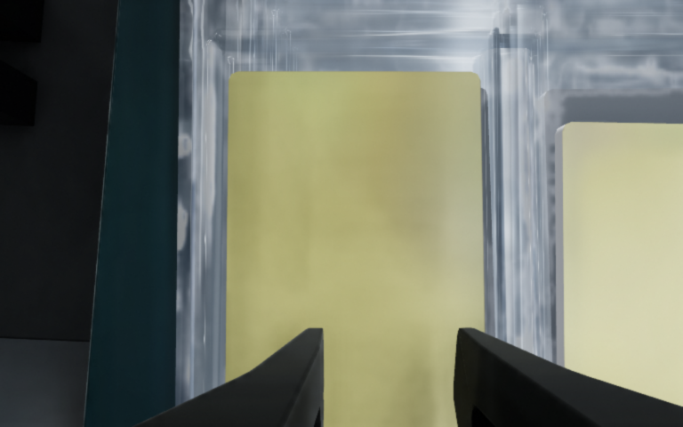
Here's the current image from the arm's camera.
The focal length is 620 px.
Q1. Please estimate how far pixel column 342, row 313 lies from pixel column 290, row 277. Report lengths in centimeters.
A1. The real-world distance between pixel column 342, row 313 and pixel column 290, row 277 is approximately 1.3 centimeters.

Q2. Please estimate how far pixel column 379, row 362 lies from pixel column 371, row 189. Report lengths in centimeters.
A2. The real-world distance between pixel column 379, row 362 and pixel column 371, row 189 is approximately 3.6 centimeters.

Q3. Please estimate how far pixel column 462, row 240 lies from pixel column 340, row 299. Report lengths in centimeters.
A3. The real-world distance between pixel column 462, row 240 and pixel column 340, row 299 is approximately 2.8 centimeters.

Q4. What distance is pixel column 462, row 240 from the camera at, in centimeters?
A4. The z-distance from the camera to pixel column 462, row 240 is 13.1 centimeters.

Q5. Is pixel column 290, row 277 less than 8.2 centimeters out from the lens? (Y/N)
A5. N

